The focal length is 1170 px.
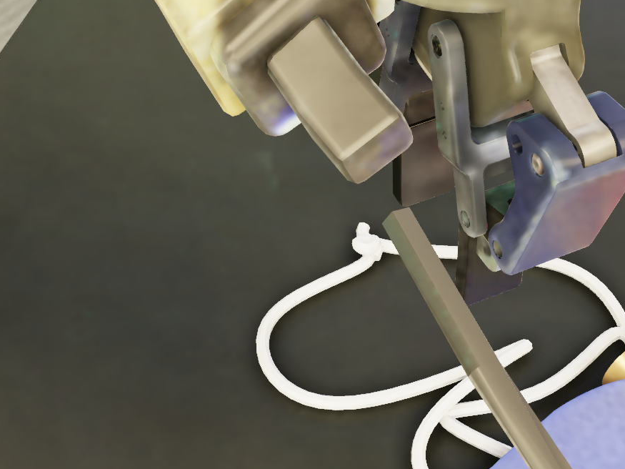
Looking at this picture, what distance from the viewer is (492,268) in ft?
1.154

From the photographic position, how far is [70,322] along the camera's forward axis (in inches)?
19.85

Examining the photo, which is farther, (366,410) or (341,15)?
(366,410)

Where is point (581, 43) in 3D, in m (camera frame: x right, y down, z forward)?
(0.068, -0.048, 0.295)

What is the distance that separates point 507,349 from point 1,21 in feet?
4.861

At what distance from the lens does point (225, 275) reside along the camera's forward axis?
515mm

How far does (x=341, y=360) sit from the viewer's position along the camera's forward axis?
1.582 feet

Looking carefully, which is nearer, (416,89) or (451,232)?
(416,89)

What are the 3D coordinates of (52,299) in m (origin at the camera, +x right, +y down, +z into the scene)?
(-0.114, 0.029, 0.513)

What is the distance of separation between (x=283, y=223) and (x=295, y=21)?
337 millimetres

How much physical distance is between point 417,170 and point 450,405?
0.106 m

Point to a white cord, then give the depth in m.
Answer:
[363,242], 0.509 m

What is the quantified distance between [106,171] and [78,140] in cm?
2.7

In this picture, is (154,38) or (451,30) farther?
(154,38)

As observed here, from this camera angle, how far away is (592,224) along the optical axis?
0.317m

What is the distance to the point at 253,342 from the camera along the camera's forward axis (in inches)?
19.33

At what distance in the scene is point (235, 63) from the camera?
0.197m

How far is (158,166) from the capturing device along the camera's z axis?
0.560m
